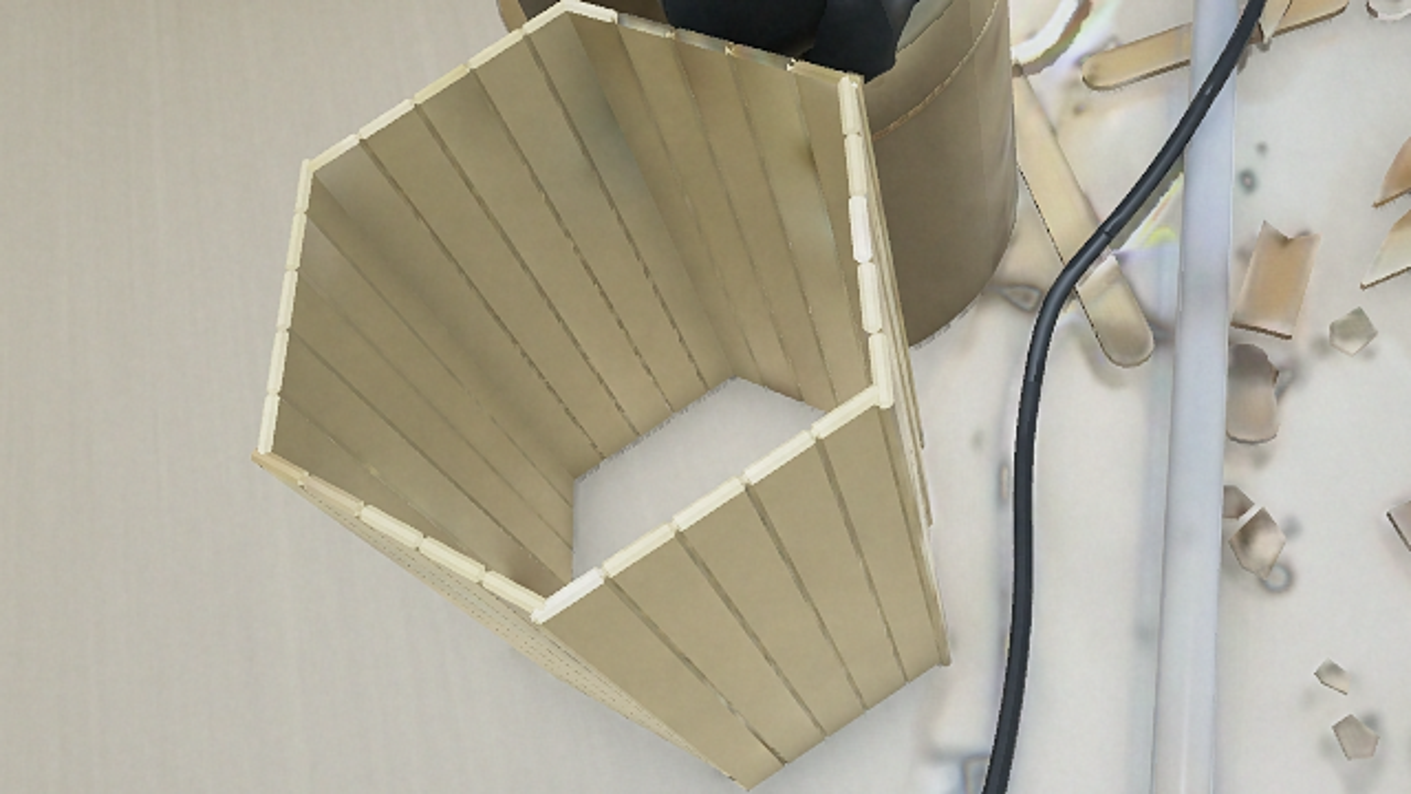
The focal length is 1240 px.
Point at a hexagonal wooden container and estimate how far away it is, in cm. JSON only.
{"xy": [655, 184], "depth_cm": 20.5}
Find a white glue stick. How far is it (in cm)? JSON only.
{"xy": [1211, 159], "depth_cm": 25.0}
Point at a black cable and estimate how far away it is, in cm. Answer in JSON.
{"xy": [1136, 197], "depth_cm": 25.1}
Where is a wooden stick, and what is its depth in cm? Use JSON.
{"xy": [1169, 54], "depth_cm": 27.5}
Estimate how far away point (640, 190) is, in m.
0.207
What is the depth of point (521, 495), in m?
0.234
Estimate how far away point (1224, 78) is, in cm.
25.4
